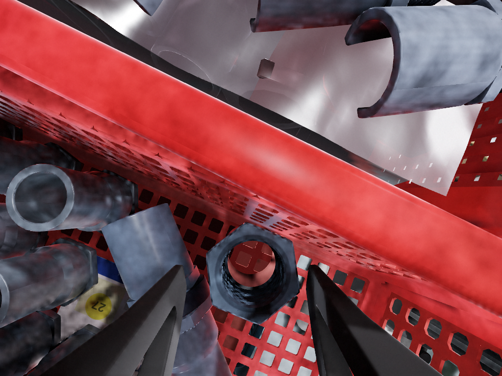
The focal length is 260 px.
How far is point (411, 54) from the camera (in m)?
0.073
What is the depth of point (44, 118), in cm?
10.2
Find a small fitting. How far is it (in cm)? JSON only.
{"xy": [27, 288], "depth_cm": 10.8}
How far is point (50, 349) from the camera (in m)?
0.143
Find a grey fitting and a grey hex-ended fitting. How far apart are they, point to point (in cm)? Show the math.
Grey fitting: pixel (457, 50), depth ≈ 7.6 cm
Grey hex-ended fitting: pixel (278, 282), depth ≈ 10.8 cm
Offset across the image ≈ 9.3 cm
Depth offset = 10.8 - 7.6 = 3.2 cm
Distance = √(offset across the image² + depth offset²) = √(9.3² + 3.2²) = 9.8 cm
